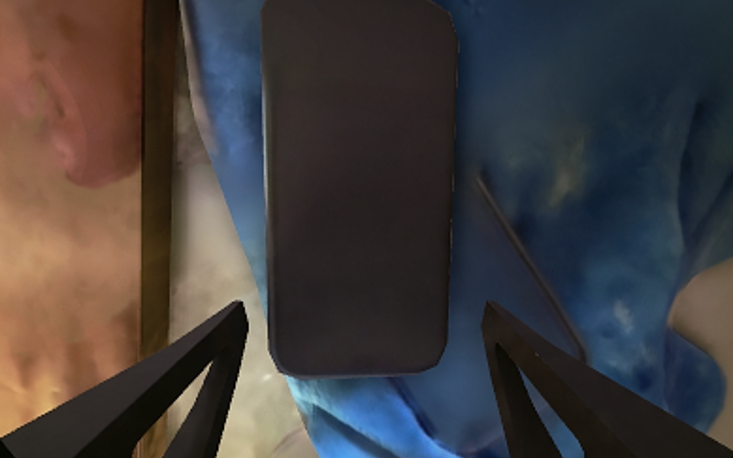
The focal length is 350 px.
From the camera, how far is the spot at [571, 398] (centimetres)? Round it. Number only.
8

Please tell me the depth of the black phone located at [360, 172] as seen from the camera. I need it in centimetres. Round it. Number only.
14

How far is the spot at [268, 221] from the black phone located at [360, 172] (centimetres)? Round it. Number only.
4

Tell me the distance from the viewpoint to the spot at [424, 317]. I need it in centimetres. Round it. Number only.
15

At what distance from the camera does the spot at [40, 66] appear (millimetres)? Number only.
142

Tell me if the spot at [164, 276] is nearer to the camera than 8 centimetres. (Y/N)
N

